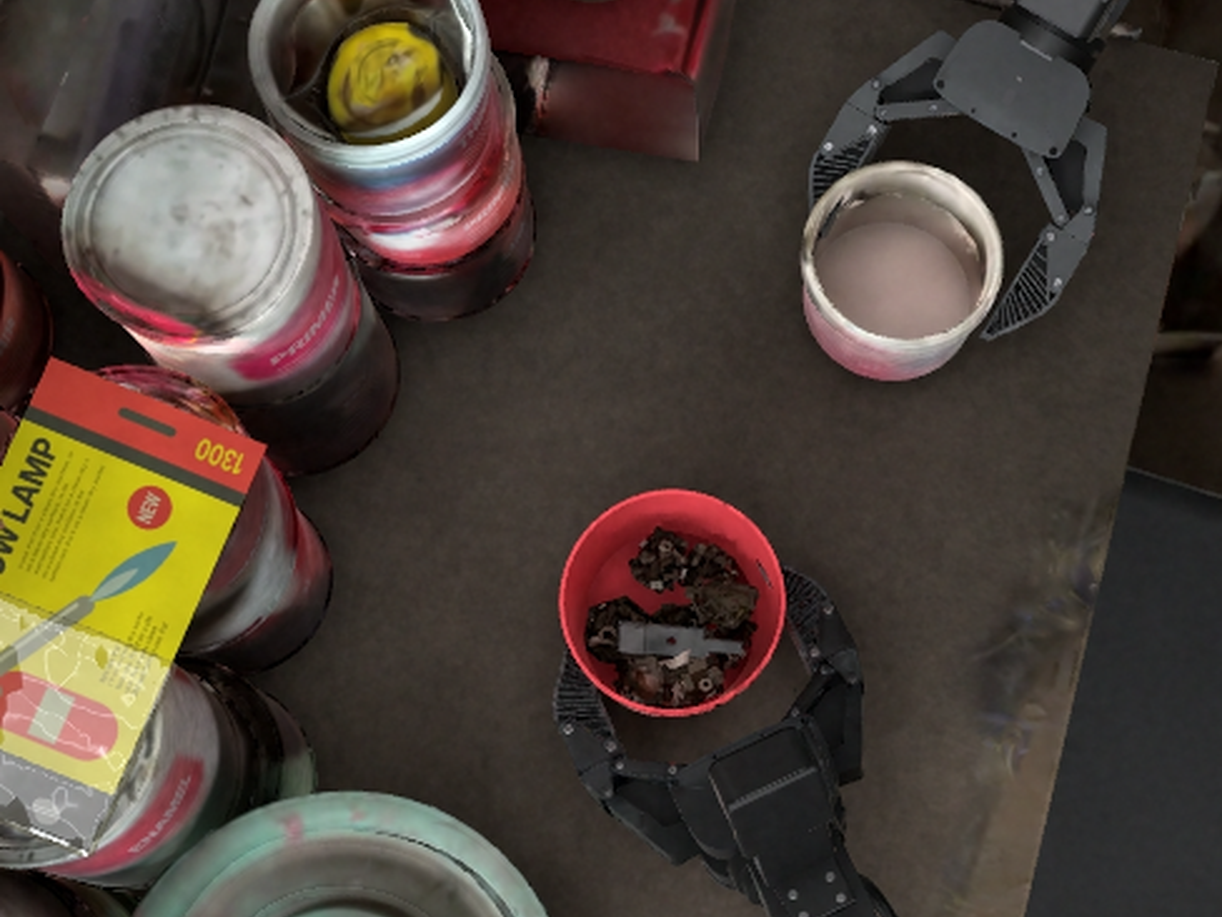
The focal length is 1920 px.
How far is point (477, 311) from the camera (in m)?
1.044
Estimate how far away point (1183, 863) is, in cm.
138.7
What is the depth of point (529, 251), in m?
1.052
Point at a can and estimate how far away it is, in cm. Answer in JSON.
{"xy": [154, 204], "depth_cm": 81.2}
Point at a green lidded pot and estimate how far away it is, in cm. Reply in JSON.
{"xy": [469, 843], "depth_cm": 88.6}
